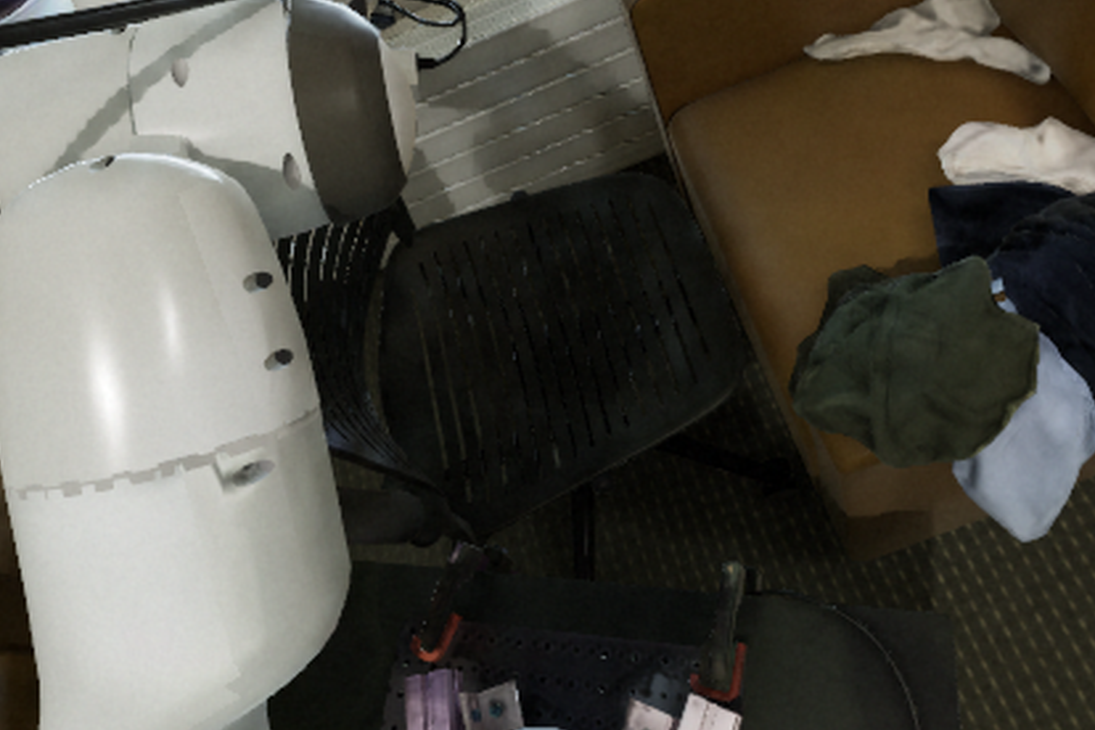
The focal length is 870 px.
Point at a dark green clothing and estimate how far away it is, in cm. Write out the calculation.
Location: (887, 368)
Opposite edges: (907, 275), (921, 464)
Span in the image = sqrt((921 - 907)**2 + (464 - 275)**2) = 190 px
True span ~ 17.5 cm
Depth = focal length * true span / span in the image = 870 * 17.5 / 190 = 80.1 cm
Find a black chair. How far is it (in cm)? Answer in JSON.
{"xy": [575, 387], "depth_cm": 117.9}
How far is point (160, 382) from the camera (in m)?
0.284
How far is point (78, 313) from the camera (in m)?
0.281
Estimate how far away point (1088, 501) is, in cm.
134.4
